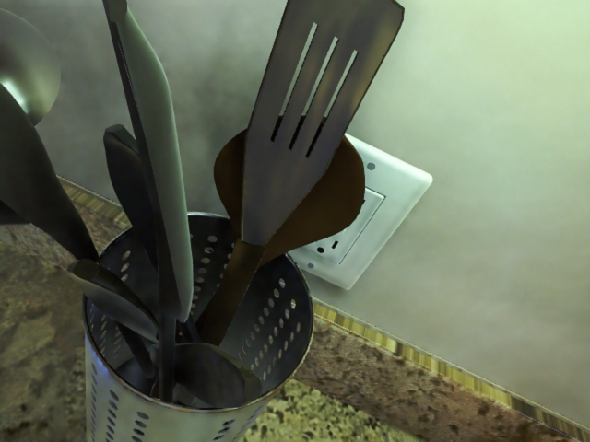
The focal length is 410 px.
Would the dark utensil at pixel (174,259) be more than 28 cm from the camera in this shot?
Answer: No
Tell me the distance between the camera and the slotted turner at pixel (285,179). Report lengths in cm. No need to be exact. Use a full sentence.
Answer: Relative to the camera, the slotted turner at pixel (285,179) sits at a depth of 19 cm.
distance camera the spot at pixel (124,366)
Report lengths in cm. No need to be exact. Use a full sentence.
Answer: The camera depth at the spot at pixel (124,366) is 34 cm.
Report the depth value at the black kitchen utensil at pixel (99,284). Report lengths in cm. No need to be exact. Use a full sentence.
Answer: Measured from the camera, the black kitchen utensil at pixel (99,284) is 14 cm away.
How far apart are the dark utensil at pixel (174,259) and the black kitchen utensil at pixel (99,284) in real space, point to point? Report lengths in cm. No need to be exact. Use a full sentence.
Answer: The actual distance between the dark utensil at pixel (174,259) and the black kitchen utensil at pixel (99,284) is close to 4 cm.
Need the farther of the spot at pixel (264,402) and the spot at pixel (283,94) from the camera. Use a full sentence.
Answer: Ranking the spot at pixel (264,402) and the spot at pixel (283,94) by depth, the farther comes out as the spot at pixel (264,402).
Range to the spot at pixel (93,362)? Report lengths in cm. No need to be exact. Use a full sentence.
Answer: The distance between the lens and the spot at pixel (93,362) is 19 cm.
